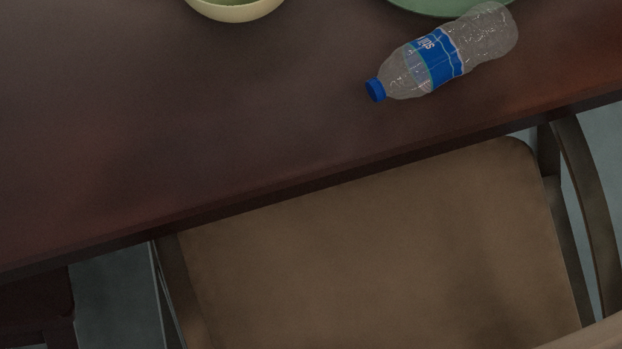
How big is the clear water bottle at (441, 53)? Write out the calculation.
Real span ≈ 18.3 cm
Endpoints: (382, 83), (512, 18)
Span in pixels = √((512 - 382)² + (83 - 18)²) = 145 px
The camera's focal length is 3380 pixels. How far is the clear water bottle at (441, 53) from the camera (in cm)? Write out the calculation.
Depth = focal length · real span / span in pixels = 3380 · 18.3 / 145 = 426.6 cm
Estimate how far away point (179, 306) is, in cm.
416.4
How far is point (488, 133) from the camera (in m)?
4.242
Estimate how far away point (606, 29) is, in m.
4.244
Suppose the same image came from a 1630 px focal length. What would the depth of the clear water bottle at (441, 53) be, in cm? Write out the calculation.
Depth = focal length · real span / span in pixels = 1630 · 18.3 / 145 = 205.7 cm
